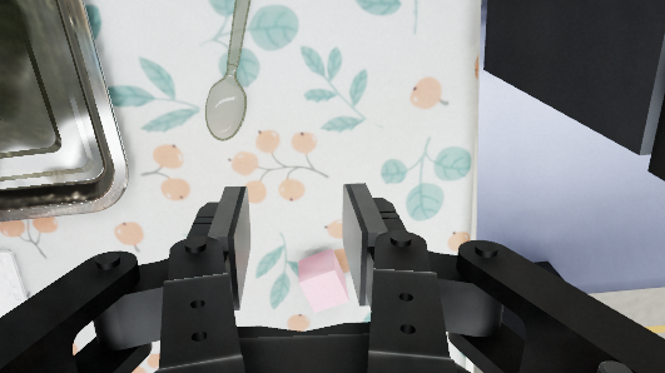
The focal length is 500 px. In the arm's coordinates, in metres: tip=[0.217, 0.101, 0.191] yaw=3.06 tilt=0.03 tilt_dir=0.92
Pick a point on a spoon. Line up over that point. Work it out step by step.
Spoon: pixel (226, 110)
Going straight down, the gripper lands at: (295, 71)
Offset right in the image ≈ -0.055 m
Offset up in the image ≈ -0.030 m
Image right, in the arm's axes = (cos(yaw), sin(yaw)) = (cos(3.06), sin(3.06)) = (-0.997, 0.082)
Image up, in the arm's axes = (-sin(yaw), cos(yaw)) = (-0.082, -0.997)
Move = offset right × image right + offset up × image up = -0.055 × (-0.997, 0.082) + (-0.030) × (-0.082, -0.997) = (0.057, 0.025) m
Target = tip + move = (0.217, 0.101) + (0.057, 0.025) = (0.274, 0.126) m
Distance to move = √(0.057² + 0.025²) = 0.062 m
Lined up to begin with (within 0.02 m)? 0.062 ≥ 0.02, so no
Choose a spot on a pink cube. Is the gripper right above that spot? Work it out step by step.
Pink cube: pixel (321, 272)
Going straight down, the gripper lands at: (295, 71)
Offset right in the image ≈ 0.018 m
Offset up in the image ≈ -0.161 m
Image right, in the arm's axes = (cos(yaw), sin(yaw)) = (cos(3.06), sin(3.06)) = (-0.997, 0.082)
Image up, in the arm's axes = (-sin(yaw), cos(yaw)) = (-0.082, -0.997)
Move = offset right × image right + offset up × image up = 0.018 × (-0.997, 0.082) + (-0.161) × (-0.082, -0.997) = (-0.005, 0.162) m
Target = tip + move = (0.217, 0.101) + (-0.005, 0.162) = (0.212, 0.263) m
Distance to move = √((-0.005)² + 0.162²) = 0.162 m
Lined up (within 0.02 m)? 0.162 ≥ 0.02, so no
